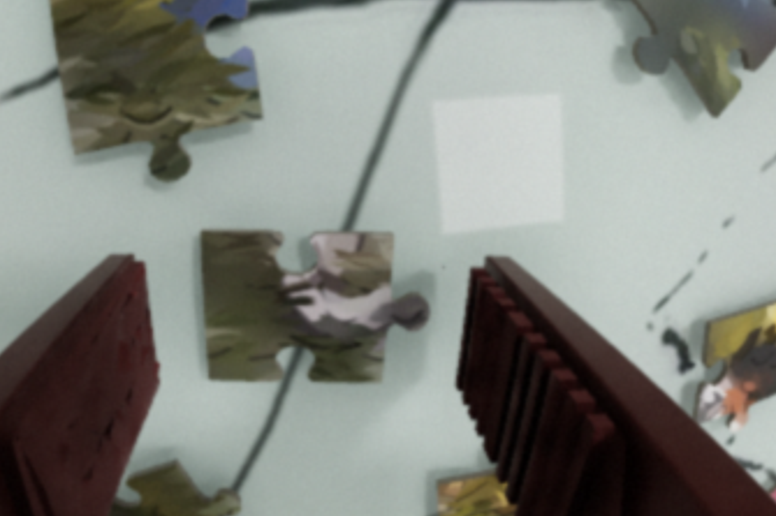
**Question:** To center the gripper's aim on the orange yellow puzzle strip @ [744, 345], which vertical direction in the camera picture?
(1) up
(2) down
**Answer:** 2

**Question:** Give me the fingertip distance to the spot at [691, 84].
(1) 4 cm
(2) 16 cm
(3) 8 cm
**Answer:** 3

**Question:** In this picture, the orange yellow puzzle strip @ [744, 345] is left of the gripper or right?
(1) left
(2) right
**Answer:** 2

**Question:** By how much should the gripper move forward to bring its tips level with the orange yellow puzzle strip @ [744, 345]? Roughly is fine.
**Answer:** 1 cm

